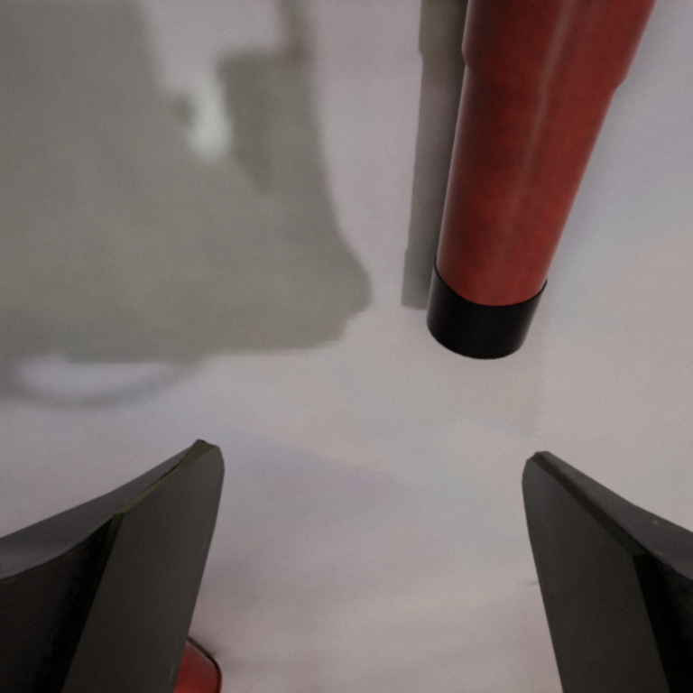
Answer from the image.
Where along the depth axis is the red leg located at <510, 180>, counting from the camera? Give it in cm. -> It's roughly 15.4 centimetres from the lens.
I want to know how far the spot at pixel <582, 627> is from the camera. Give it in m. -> Estimated at 0.106 metres.
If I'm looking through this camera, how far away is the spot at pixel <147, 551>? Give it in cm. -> The depth is 10.3 centimetres.
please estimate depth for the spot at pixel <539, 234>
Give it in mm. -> The camera is 166 millimetres from the spot at pixel <539, 234>.
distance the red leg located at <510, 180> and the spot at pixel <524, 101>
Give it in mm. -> The distance is about 20 millimetres.
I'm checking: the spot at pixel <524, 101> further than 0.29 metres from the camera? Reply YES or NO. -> NO
